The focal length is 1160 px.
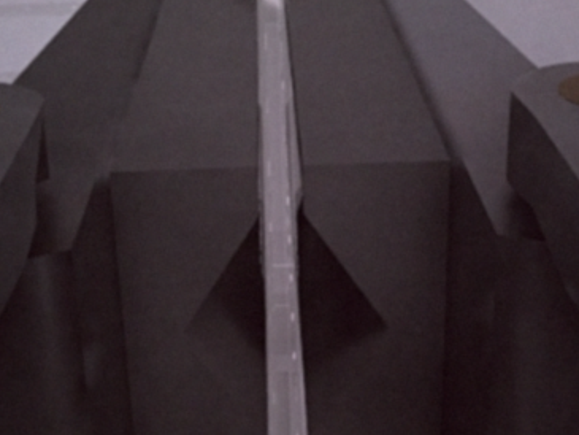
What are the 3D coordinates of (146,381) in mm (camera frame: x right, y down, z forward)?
(-8, 9, 64)

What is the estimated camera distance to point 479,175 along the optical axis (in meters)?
0.05

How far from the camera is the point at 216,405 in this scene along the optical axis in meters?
0.07

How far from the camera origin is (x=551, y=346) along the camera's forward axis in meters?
0.05

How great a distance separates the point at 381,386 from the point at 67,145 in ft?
0.07

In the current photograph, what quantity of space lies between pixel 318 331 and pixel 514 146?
0.03 meters

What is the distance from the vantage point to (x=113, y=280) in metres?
0.06

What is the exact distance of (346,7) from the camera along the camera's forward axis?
9.1cm

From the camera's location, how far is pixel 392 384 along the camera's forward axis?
0.07 meters

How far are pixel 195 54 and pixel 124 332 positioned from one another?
0.02m

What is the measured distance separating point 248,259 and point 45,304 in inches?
1.45

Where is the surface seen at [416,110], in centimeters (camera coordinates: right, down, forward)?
(0.7, -0.6, 6.7)

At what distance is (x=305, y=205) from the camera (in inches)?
2.37

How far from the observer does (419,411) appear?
6.5cm

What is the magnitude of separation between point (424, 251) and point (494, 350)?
0.01m

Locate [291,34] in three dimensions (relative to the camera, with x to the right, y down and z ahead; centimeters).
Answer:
(0.0, -1.3, 8.4)

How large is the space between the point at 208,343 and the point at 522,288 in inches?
0.92

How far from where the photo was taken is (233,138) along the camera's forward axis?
63mm
